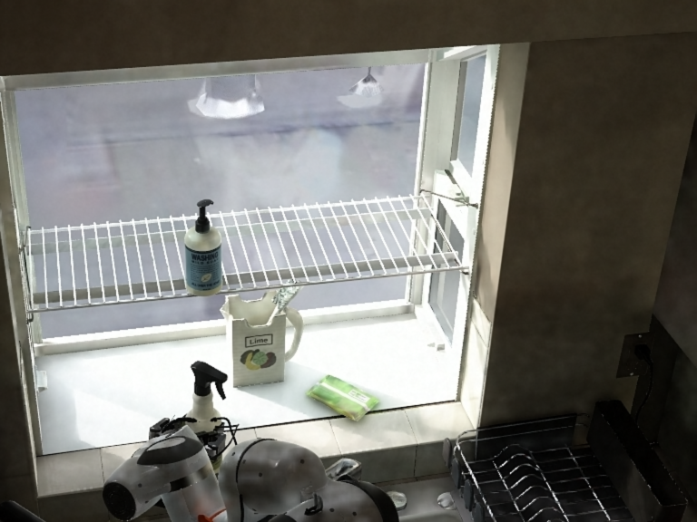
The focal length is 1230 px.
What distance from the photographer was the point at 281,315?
98.11 inches

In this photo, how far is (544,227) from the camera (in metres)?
2.225

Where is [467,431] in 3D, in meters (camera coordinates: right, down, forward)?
(0.237, 0.340, 2.442)

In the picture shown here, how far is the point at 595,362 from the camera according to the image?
96.22 inches

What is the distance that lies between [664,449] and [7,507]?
138.6cm

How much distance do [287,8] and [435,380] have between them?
1022mm

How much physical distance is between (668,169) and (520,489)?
707 mm

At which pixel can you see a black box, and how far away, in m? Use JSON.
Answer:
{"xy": [641, 488], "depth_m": 2.312}

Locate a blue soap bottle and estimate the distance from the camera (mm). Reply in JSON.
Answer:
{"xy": [201, 249], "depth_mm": 2209}

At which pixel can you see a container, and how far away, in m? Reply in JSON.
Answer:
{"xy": [254, 362], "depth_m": 2.542}

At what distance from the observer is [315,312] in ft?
9.073

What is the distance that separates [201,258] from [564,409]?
2.671 feet

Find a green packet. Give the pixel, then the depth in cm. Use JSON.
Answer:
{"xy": [329, 392], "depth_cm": 254.3}

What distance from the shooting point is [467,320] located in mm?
2453

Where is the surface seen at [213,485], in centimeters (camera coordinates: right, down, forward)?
(-22.2, 37.1, 202.8)

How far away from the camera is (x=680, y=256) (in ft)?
7.465

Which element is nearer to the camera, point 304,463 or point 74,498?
point 304,463

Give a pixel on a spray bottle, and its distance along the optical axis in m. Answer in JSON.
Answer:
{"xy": [202, 403], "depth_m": 2.266}

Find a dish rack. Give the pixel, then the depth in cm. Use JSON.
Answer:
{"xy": [525, 442], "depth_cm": 250.3}

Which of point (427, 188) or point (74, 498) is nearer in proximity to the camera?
point (74, 498)

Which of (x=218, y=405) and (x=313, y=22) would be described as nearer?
(x=313, y=22)

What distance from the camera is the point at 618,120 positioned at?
213.5 cm

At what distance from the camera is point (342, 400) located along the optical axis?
2.527m
